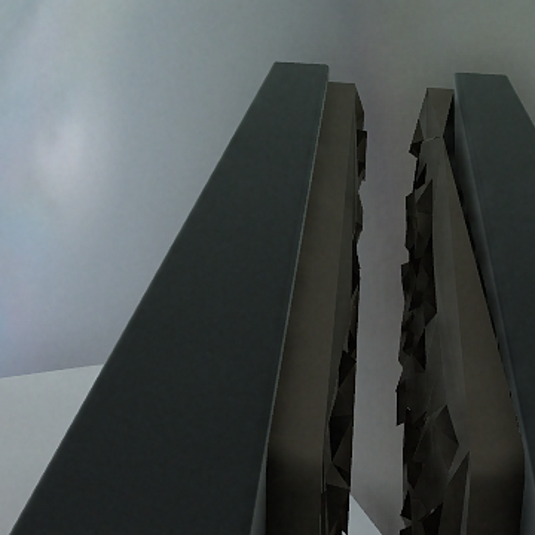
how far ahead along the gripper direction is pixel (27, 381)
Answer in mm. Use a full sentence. Only counting the approach direction, pixel (27, 381) is forward of the fingertip plane by 24 mm.
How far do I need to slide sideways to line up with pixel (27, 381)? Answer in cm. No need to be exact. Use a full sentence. The side-to-side move that centers the gripper on pixel (27, 381) is 4 cm left.
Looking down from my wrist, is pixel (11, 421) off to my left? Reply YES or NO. YES
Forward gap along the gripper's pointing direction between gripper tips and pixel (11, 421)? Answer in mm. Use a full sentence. The forward offset of pixel (11, 421) from the gripper's fingertips along the gripper's pointing direction is 9 mm.
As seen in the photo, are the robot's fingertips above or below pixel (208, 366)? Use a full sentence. In the photo, the robot's fingertips are above pixel (208, 366).
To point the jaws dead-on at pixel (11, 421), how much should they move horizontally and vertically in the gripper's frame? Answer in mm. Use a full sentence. To line the gripper up with pixel (11, 421) in its own frame, it should move 36 mm left and 24 mm down.
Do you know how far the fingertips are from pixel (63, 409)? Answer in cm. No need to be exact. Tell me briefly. Straight-line range from the fingertips to pixel (63, 409): 4 cm.
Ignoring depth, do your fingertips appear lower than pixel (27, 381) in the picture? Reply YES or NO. NO.
